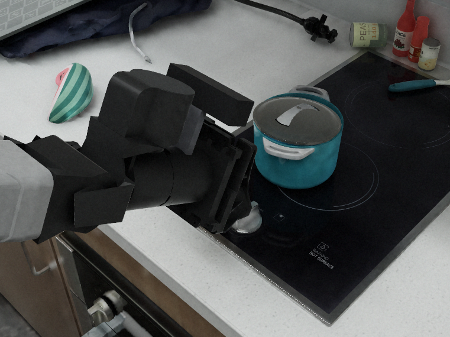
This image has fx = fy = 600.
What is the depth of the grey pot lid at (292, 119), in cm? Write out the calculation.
Physical size: about 11.2 cm
Opposite edges: (252, 114), (341, 127)
Size in the image = sqrt((341 - 252)^2 + (127 - 114)^2) = 90 px
Depth = focal length * physical size / size in the image = 600 * 11.2 / 90 = 74.7 cm
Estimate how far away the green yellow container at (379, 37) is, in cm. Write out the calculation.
Physical size: about 6.9 cm
Opposite edges: (349, 34), (387, 34)
Size in the image = 387 - 349 = 38 px
Depth = focal length * physical size / size in the image = 600 * 6.9 / 38 = 108.9 cm
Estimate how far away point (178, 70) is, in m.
0.565
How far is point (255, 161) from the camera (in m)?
0.786
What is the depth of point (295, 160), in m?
0.730
